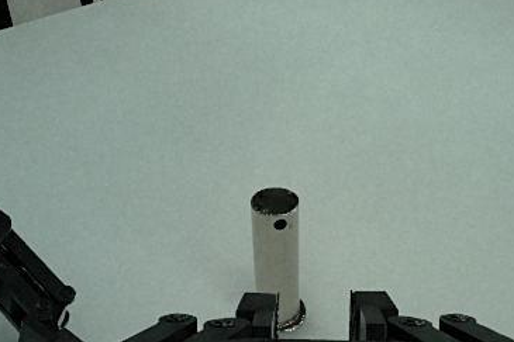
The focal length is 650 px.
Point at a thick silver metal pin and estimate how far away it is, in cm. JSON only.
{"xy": [285, 252], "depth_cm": 26.3}
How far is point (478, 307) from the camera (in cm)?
29.9
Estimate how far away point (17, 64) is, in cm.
53.4
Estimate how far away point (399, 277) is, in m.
0.316
